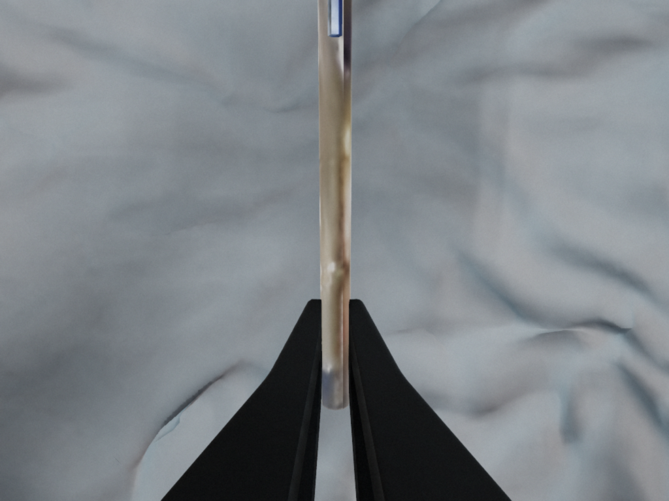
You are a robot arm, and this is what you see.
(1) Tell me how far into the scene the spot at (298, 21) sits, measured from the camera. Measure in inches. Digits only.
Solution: 8.1
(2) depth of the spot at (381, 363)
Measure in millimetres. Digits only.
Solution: 76
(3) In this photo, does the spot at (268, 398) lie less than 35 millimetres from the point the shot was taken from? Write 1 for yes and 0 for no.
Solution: 0
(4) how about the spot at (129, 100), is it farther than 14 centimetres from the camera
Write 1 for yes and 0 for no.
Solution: 1
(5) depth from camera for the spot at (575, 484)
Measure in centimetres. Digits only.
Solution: 17.7
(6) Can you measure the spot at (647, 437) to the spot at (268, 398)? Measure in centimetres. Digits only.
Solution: 19.2
